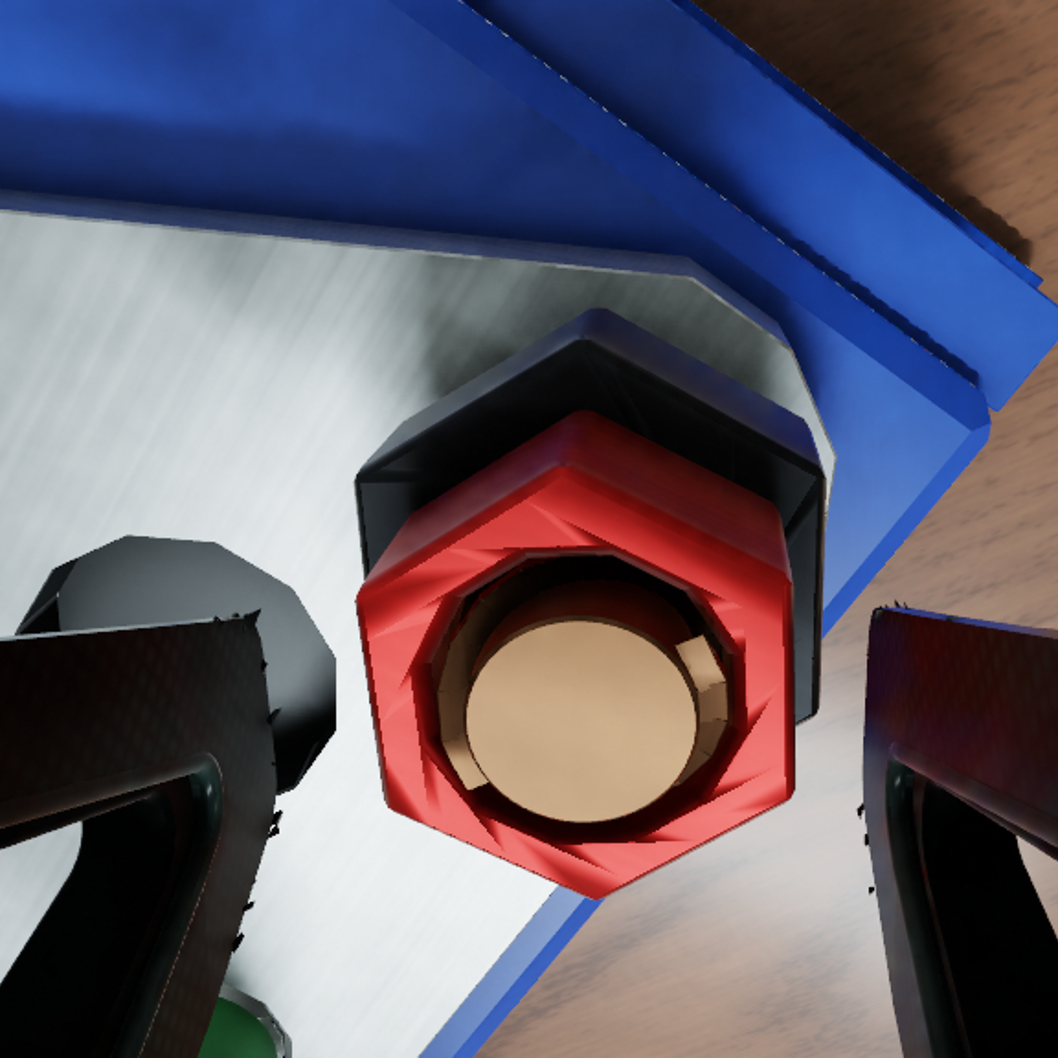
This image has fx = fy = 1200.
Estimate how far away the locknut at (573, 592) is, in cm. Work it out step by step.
Physical size: about 3.4 cm
Edge pixels: (549, 426), (617, 890)
Size in the image = sqrt((617 - 549)^2 + (890 - 426)^2) = 469 px
Depth = focal length * physical size / size in the image = 1200 * 3.4 / 469 = 8.7 cm
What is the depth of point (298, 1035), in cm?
14.9
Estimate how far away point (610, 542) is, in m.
0.080
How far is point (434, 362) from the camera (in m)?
0.119
